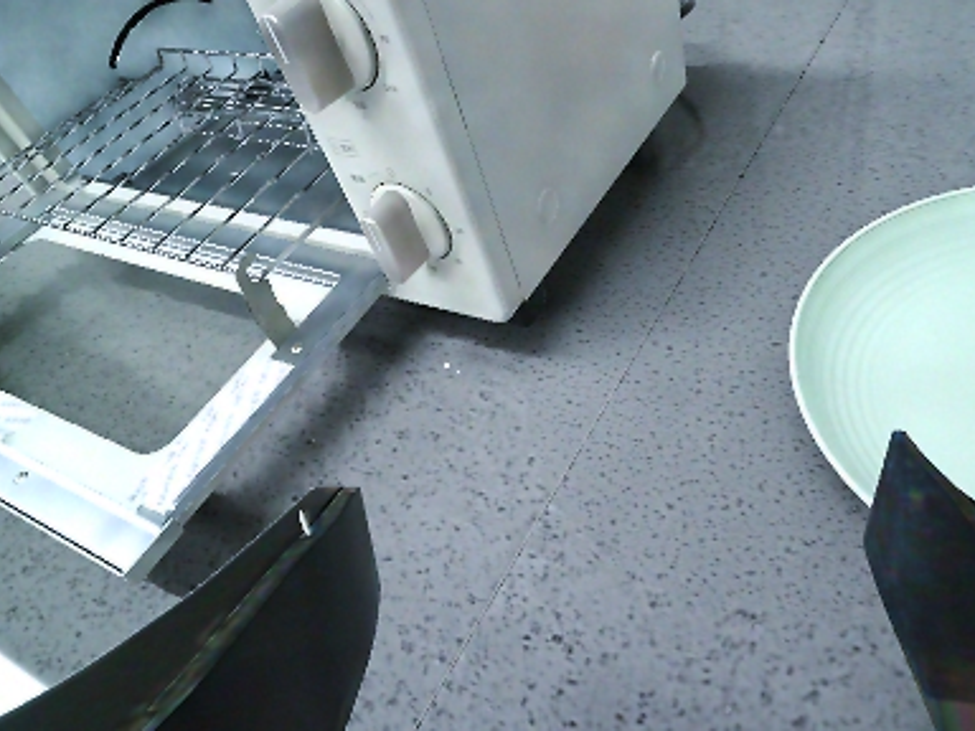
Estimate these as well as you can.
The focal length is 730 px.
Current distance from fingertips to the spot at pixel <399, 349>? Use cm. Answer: About 25.9 centimeters
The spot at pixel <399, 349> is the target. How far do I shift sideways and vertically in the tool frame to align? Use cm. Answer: 9.2 centimeters to the left / 8.3 centimeters down
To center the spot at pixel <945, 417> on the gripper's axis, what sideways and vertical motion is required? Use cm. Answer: 12.8 centimeters to the right / 6.5 centimeters down
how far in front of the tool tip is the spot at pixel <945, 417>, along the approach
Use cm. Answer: About 13.4 centimeters
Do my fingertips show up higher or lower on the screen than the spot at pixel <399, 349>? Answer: Lower
